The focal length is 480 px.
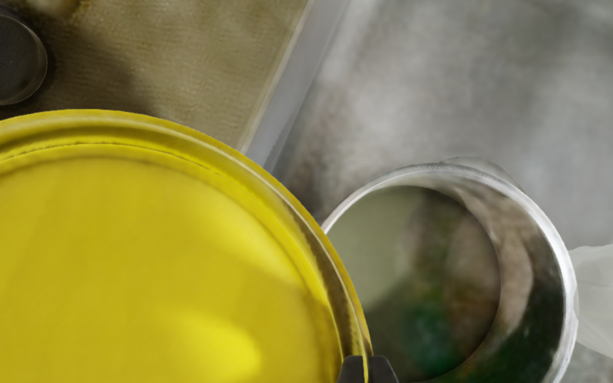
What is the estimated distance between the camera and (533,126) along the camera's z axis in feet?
1.045

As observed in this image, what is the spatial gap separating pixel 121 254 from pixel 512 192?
16.4cm

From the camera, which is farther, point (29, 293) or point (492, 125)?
point (492, 125)

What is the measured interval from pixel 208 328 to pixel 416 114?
249 millimetres

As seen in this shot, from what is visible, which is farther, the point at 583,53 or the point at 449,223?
the point at 583,53

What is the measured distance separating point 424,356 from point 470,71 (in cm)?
18.7

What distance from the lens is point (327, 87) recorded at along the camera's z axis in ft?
0.989

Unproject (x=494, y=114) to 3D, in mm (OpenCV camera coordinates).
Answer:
(129, -53, 319)

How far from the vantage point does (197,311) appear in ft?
0.338

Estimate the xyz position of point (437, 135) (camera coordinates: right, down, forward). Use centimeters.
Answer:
(8.9, -3.8, 31.8)

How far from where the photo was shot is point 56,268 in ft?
0.344

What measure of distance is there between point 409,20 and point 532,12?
0.285 feet

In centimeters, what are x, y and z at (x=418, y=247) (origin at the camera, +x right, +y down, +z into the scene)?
(6.5, 3.2, 27.3)

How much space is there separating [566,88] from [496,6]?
2.96 inches

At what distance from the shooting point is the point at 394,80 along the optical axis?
1.043ft

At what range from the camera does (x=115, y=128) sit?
4.24 inches

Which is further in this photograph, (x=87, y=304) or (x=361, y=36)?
(x=361, y=36)

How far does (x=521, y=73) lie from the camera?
0.319 metres

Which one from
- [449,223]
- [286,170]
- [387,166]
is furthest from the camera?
[387,166]

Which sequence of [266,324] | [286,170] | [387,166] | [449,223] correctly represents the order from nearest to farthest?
1. [266,324]
2. [449,223]
3. [286,170]
4. [387,166]

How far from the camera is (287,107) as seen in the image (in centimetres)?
24.3

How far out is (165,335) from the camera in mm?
103

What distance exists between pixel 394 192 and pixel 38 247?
0.200m
